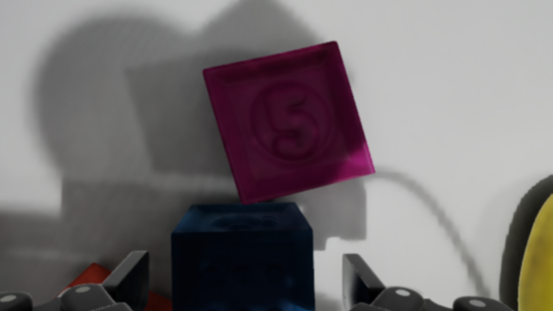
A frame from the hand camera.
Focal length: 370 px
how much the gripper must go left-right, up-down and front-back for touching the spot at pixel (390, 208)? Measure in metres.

0.077 right, then 0.019 up, then 0.032 forward

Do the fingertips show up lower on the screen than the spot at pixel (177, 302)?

no

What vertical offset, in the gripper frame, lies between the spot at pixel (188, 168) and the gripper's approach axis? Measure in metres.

0.040 up

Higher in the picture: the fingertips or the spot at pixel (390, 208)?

the spot at pixel (390, 208)

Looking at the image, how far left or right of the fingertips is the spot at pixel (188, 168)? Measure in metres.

0.030 left

